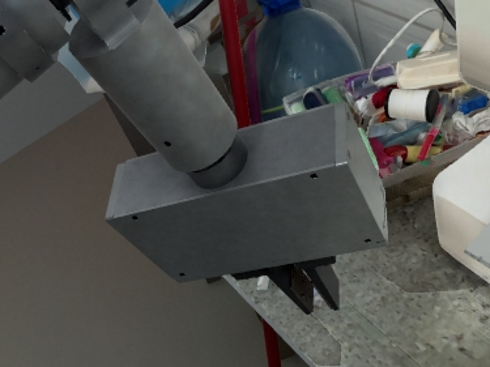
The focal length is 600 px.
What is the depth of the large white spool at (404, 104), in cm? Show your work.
True size ~ 4.7 cm
Edges: (384, 104), (437, 105)
Apparent size = sqrt((437 - 384)**2 + (105 - 104)**2) = 53 px
Depth = focal length * true size / apparent size = 600 * 4.7 / 53 = 53.2 cm
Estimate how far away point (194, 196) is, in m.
0.328
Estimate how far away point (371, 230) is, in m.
0.345
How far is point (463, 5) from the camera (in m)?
0.328
